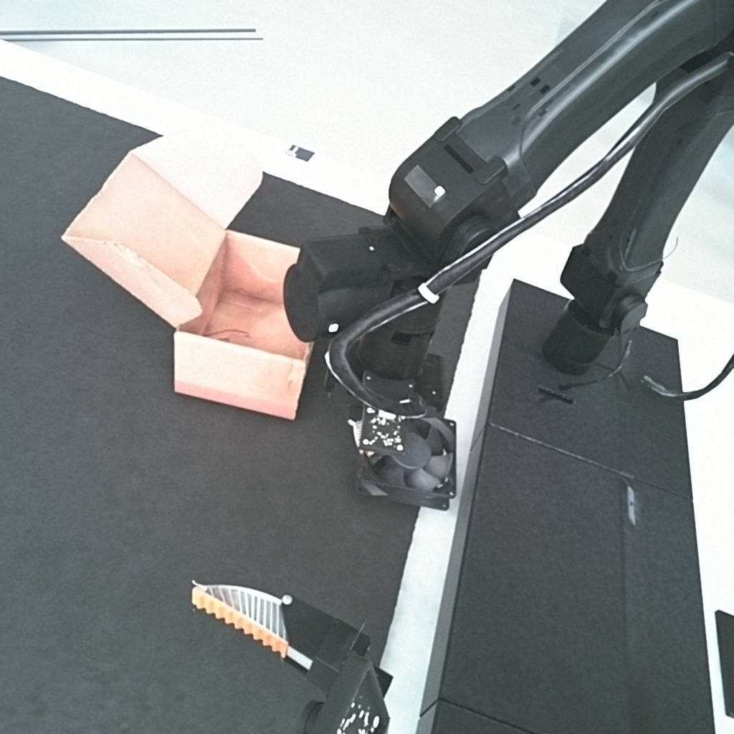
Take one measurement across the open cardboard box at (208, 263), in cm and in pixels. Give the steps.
Real span: about 29.5 cm
Edges: (127, 154), (301, 388)
Span in the image = sqrt((301 - 127)^2 + (388 - 154)^2) = 292 px
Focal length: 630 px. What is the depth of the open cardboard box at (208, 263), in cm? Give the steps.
Depth = focal length * real span / span in the image = 630 * 29.5 / 292 = 63.6 cm
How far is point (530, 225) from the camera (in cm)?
40.8
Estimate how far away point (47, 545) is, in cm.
51.3
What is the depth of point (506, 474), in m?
0.61
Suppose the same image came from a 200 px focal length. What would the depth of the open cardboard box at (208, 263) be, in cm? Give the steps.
Depth = focal length * real span / span in the image = 200 * 29.5 / 292 = 20.2 cm
